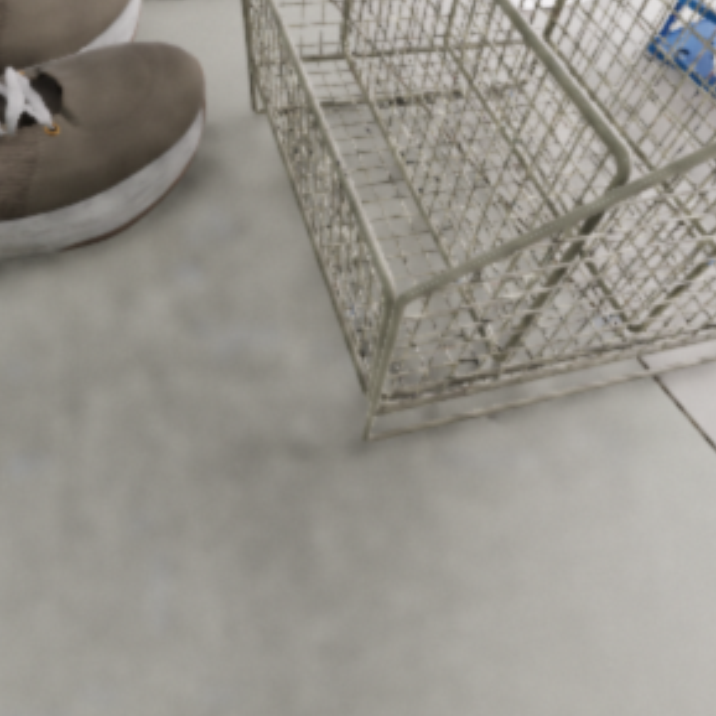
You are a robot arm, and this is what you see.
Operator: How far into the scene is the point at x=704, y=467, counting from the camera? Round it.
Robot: The camera is 0.29 meters from the point at x=704, y=467.
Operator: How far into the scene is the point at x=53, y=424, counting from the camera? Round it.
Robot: The camera is 0.25 meters from the point at x=53, y=424.
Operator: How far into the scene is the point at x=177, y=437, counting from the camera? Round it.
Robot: The camera is 0.26 meters from the point at x=177, y=437.
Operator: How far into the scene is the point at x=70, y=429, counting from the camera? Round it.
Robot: The camera is 0.25 meters from the point at x=70, y=429.
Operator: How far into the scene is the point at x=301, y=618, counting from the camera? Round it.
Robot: The camera is 0.23 meters from the point at x=301, y=618.
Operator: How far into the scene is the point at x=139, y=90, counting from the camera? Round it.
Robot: The camera is 0.28 meters from the point at x=139, y=90.
